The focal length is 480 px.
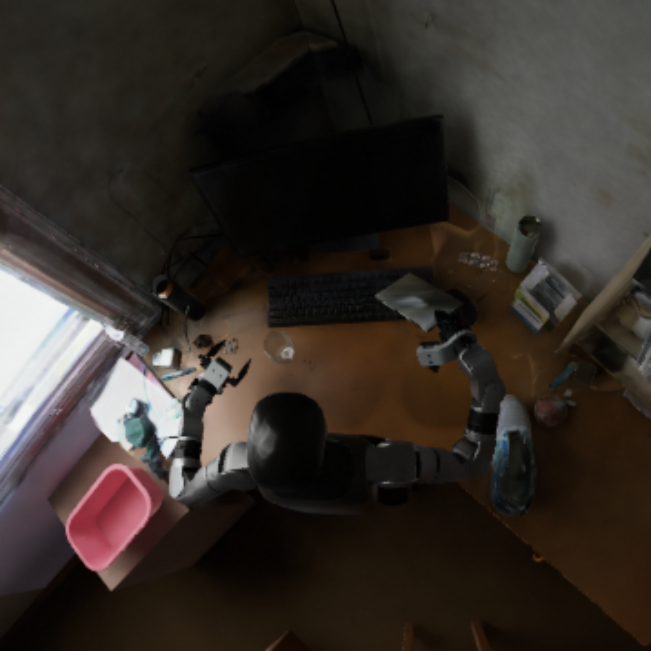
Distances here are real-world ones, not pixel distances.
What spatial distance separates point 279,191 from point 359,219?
0.206 metres

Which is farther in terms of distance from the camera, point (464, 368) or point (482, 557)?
point (482, 557)

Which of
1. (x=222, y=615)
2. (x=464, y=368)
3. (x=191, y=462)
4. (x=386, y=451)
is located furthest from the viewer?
(x=222, y=615)

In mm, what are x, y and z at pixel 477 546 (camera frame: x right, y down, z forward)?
(590, 836, 1622)

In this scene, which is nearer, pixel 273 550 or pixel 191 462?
pixel 191 462

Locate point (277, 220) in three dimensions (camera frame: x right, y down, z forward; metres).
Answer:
(-0.111, -0.244, 1.087)

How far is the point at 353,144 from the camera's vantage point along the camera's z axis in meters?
0.907

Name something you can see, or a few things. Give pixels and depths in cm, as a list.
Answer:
- pink plastic basin [88,530]: 127.1 cm
- grey thermos flask [520,237]: 99.5 cm
- black monitor [302,175]: 97.1 cm

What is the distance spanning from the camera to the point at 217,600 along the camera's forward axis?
68.30 inches

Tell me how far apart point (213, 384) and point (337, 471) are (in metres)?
0.416

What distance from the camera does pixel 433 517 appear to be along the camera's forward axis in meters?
1.691

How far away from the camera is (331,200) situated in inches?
41.04

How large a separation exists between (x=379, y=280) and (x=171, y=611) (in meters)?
1.681

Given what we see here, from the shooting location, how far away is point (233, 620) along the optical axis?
1.696 m

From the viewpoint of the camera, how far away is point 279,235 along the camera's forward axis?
113.1 cm

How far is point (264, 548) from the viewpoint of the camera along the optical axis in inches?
69.85

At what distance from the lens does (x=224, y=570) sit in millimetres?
1773

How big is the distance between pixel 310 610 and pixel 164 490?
84.2 cm
